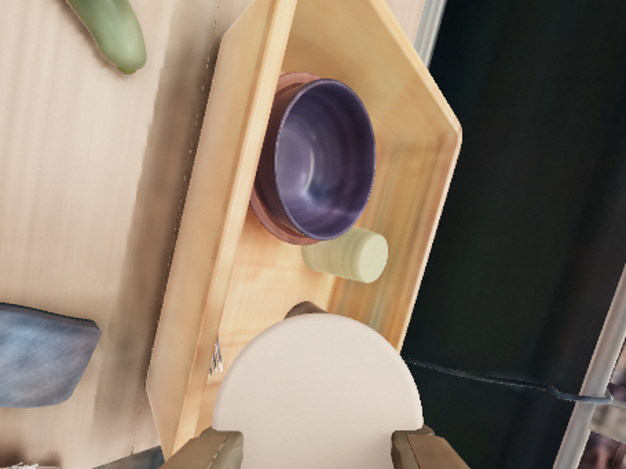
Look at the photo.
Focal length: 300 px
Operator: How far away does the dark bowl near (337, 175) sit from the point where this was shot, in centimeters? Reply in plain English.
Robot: The dark bowl near (337, 175) sits 36.6 cm from the camera.
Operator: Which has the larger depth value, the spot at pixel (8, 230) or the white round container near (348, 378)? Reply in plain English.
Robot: When the spot at pixel (8, 230) and the white round container near (348, 378) are compared by camera distance, the farther is the spot at pixel (8, 230).
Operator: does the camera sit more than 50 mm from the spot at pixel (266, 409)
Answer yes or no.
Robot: yes
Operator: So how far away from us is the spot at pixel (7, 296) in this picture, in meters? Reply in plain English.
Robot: From where the picture was taken, the spot at pixel (7, 296) is about 0.224 m away.
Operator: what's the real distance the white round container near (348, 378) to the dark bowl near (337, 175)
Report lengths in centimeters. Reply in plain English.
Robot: distance from the white round container near (348, 378) to the dark bowl near (337, 175) is roughly 30.9 cm
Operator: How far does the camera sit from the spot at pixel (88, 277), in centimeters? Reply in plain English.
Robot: The camera sees the spot at pixel (88, 277) at a depth of 25.4 cm.
